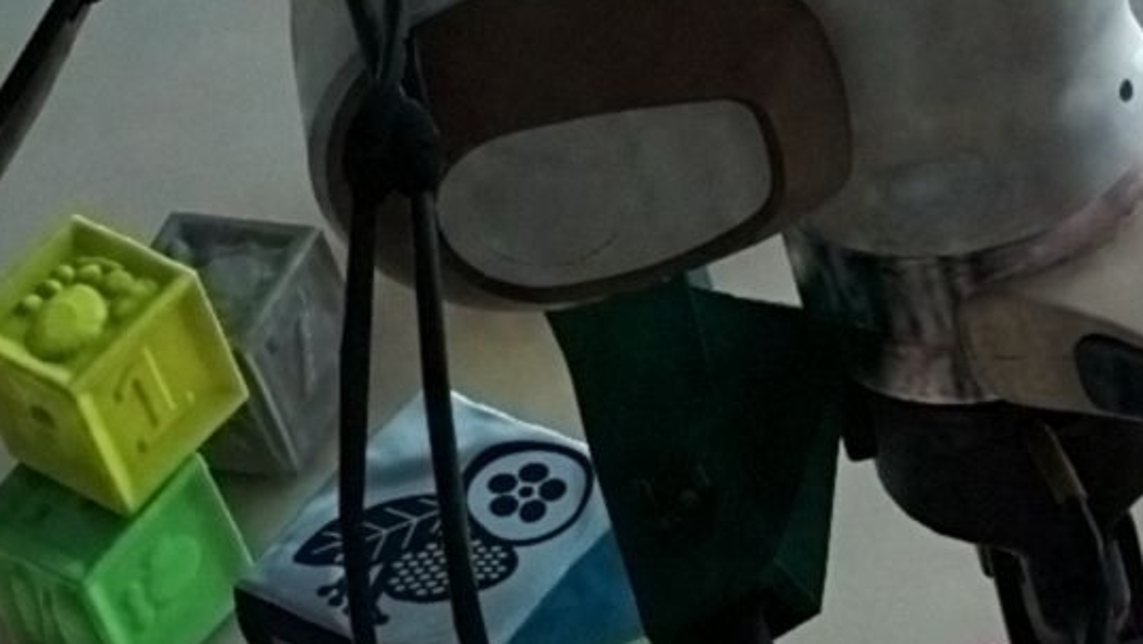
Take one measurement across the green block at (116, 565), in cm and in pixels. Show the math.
True size ~ 7.7 cm
Edge pixels: (4, 619), (229, 513)
Size in the image = sqrt((229 - 4)**2 + (619 - 513)**2) = 249 px
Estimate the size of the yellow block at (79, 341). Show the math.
True size ~ 7.4 cm
Edge pixels: (10, 272), (190, 452)
Size in the image = sqrt((190 - 10)**2 + (452 - 272)**2) = 255 px
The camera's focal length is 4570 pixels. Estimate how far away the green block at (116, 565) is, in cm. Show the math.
Distance = focal length * true size / size in the image = 4570 * 7.7 / 249 = 141.3 cm
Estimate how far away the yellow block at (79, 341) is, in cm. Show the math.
Distance = focal length * true size / size in the image = 4570 * 7.4 / 255 = 132.6 cm
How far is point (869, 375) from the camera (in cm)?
102.6
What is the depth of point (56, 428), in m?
1.320
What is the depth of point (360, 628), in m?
0.886
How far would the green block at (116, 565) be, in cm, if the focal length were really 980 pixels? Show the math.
Distance = focal length * true size / size in the image = 980 * 7.7 / 249 = 30.3 cm
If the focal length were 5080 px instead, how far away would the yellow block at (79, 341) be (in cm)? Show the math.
Distance = focal length * true size / size in the image = 5080 * 7.4 / 255 = 147.4 cm
